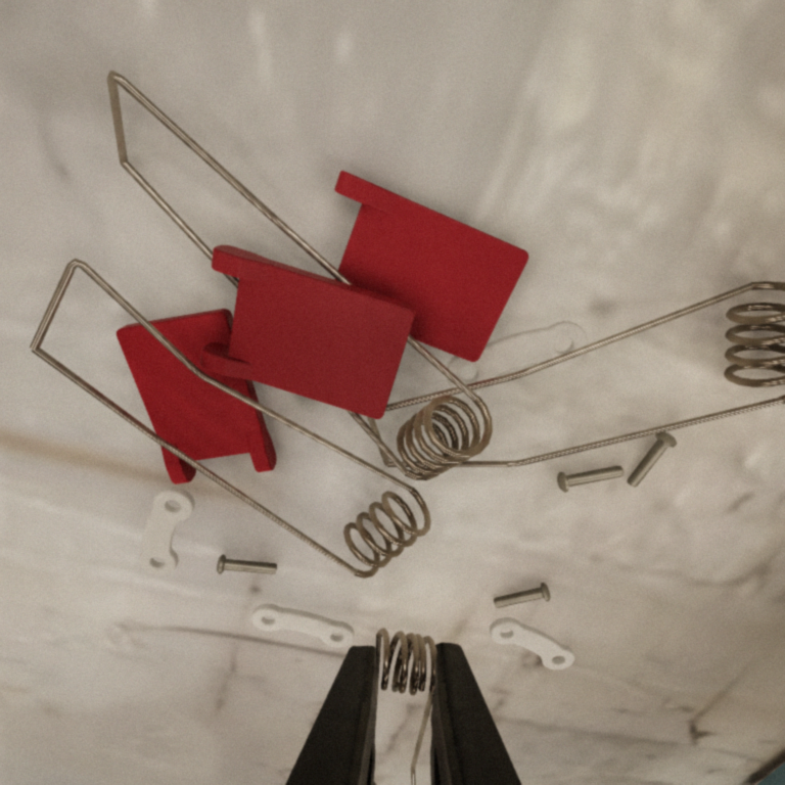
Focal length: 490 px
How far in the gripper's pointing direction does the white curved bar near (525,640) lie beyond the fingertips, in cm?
0.9 cm
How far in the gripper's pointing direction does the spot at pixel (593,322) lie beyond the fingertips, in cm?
0.9 cm
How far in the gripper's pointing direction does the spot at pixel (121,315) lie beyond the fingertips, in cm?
0.7 cm
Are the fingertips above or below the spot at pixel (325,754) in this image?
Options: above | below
above
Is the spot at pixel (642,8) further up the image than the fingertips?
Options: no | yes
yes
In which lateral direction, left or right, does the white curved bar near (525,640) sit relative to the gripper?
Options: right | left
right
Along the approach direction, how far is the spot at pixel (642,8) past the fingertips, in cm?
0.7 cm
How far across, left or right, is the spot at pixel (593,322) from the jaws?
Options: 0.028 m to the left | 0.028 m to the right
0.028 m to the right
